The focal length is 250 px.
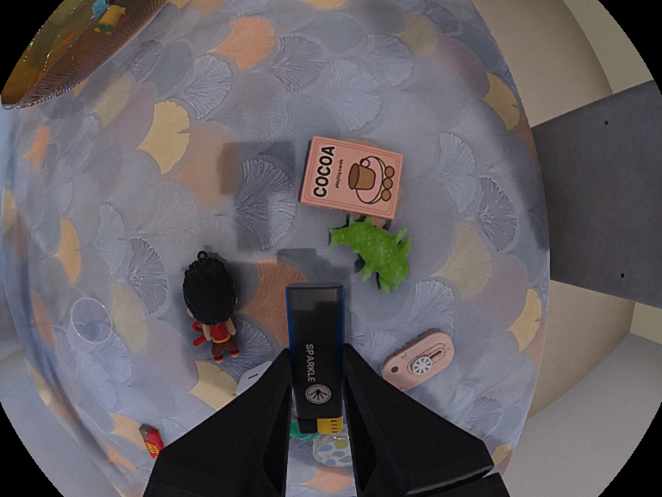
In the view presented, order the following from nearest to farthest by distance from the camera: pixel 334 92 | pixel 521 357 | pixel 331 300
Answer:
1. pixel 331 300
2. pixel 334 92
3. pixel 521 357

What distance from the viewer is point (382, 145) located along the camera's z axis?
149 millimetres

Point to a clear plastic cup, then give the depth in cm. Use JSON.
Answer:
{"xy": [81, 340], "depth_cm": 11.4}

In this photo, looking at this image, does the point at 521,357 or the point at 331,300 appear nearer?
the point at 331,300

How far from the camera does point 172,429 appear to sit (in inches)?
6.20

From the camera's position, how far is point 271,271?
0.153m

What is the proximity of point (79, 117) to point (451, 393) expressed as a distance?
426 mm

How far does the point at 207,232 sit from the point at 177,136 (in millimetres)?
74

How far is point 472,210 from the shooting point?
156mm

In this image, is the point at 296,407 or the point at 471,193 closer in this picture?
the point at 296,407

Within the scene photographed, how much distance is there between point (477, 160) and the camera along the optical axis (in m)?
0.154

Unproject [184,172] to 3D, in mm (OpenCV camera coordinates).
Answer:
(-99, -51, 144)

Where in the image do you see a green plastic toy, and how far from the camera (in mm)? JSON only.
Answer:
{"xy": [378, 257], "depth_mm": 136}

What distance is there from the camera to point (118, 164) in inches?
5.43

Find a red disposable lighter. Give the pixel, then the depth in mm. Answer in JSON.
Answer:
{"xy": [157, 443], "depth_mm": 150}

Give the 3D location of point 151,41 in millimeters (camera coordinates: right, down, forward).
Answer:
(-165, -189, 131)

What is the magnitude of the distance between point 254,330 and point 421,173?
0.494 feet

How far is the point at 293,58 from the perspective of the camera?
0.139 m

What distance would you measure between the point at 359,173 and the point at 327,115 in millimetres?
47

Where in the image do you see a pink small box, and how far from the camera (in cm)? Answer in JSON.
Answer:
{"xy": [341, 172], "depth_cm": 13.7}

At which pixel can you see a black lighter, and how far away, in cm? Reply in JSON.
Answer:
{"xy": [316, 349], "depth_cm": 9.8}

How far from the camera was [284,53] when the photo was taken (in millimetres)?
138
